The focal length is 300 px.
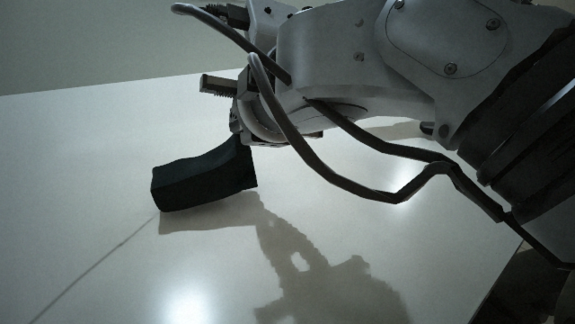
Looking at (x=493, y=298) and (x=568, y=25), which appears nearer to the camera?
(x=568, y=25)

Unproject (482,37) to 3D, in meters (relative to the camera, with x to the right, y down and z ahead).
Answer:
(0.064, -0.041, 0.097)

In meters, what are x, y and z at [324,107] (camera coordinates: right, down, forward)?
(0.018, -0.026, 0.141)

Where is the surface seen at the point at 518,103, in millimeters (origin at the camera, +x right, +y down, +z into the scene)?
(71, -18, 91)

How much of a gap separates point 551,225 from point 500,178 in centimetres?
2.0

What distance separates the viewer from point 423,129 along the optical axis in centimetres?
51.9

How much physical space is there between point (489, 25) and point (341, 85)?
0.06 m

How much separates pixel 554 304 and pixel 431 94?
0.57 metres

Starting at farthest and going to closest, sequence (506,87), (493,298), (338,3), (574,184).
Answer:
(493,298), (338,3), (506,87), (574,184)

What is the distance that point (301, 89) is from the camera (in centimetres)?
13.7

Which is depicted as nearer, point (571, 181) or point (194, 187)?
point (571, 181)

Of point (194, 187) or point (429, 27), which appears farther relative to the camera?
point (194, 187)

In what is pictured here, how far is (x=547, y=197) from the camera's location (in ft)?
0.28

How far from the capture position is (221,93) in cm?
23.6

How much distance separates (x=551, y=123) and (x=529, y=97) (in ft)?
0.03

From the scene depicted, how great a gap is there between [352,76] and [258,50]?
0.152 ft

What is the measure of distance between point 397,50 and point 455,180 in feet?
0.18

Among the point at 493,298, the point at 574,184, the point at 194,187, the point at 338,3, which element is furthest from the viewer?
the point at 493,298

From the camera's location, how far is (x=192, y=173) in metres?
0.30

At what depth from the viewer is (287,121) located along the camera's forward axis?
109 mm

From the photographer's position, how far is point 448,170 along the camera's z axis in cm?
11.3

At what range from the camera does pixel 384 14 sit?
120 millimetres

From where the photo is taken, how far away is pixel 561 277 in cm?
43.3
